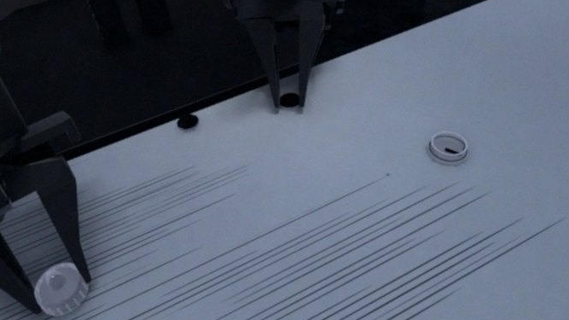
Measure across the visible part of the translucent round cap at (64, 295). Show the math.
Actual size ≈ 3.1 cm
Edge pixels: (46, 270), (74, 309)
Size in the image = sqrt((74 - 46)^2 + (309 - 270)^2) = 48 px
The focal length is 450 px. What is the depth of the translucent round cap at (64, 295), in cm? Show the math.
Depth = focal length * actual size / size in the image = 450 * 3.1 / 48 = 29.1 cm
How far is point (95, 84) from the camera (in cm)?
84.1
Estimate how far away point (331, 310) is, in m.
0.27
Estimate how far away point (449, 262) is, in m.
0.28
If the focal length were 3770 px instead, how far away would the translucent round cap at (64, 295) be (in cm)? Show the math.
Depth = focal length * actual size / size in the image = 3770 * 3.1 / 48 = 243.5 cm
